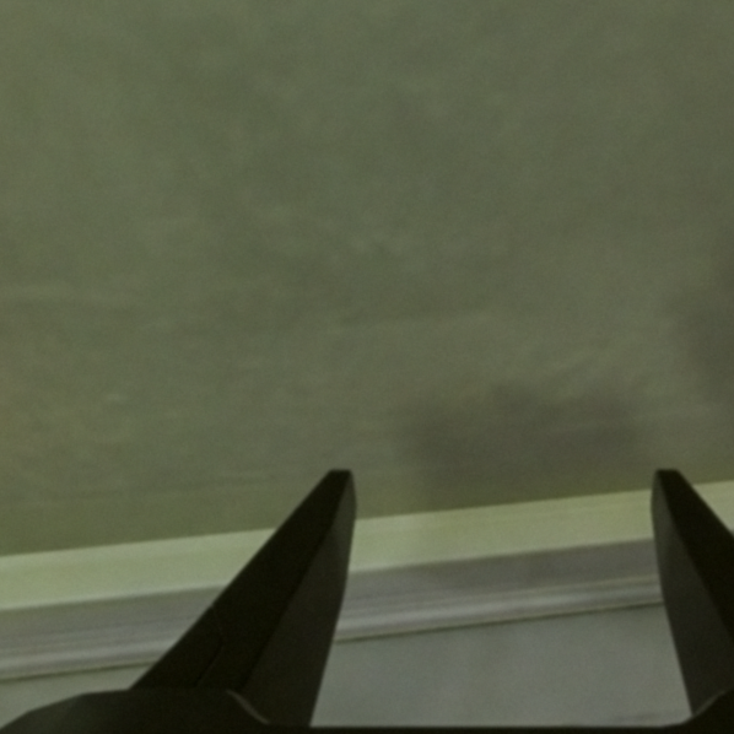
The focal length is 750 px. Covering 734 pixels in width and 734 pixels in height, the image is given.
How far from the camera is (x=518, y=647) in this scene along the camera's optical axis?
0.30 m

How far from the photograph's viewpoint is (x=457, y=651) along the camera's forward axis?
11.73 inches

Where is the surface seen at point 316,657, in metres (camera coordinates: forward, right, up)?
(0.131, -0.005, -0.045)

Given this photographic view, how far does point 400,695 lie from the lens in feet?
1.06

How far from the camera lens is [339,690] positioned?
31.9 cm

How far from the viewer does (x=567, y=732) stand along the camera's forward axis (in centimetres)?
3.0

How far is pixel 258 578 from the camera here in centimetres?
12.1

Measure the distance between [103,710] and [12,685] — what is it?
30.7 cm

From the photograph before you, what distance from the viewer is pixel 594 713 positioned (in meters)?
0.34

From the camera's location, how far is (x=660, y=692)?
0.33 m

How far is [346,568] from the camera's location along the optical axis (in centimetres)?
14.3

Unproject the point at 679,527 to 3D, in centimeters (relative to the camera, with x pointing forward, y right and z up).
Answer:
(11.8, 5.1, -2.6)

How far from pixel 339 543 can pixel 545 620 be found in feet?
0.57

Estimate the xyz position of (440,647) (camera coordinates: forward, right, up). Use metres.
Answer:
(0.295, 0.032, -0.102)
